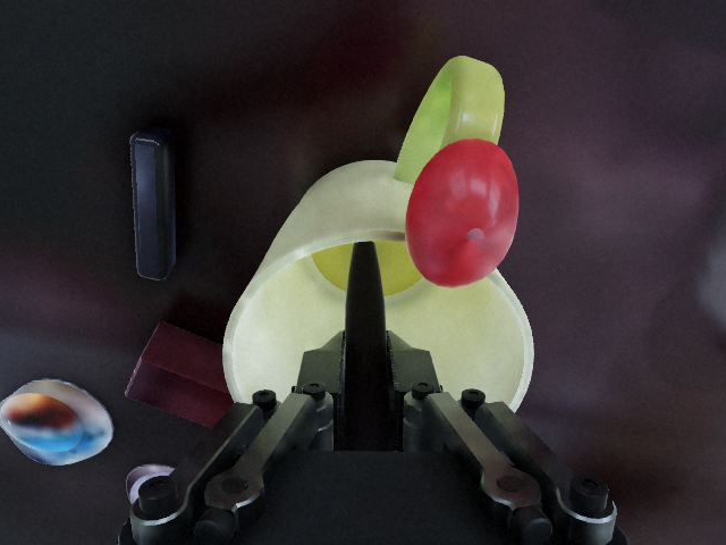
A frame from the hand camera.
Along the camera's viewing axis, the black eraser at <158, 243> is 230 mm out.
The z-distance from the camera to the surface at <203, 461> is 109 mm.
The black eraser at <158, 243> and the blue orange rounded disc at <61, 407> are 134 mm apart.
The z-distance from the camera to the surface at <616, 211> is 243 mm.
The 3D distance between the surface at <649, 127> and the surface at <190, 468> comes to 215 mm.
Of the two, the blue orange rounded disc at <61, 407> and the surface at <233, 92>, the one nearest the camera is the surface at <233, 92>.
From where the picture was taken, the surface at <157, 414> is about 304 mm away.
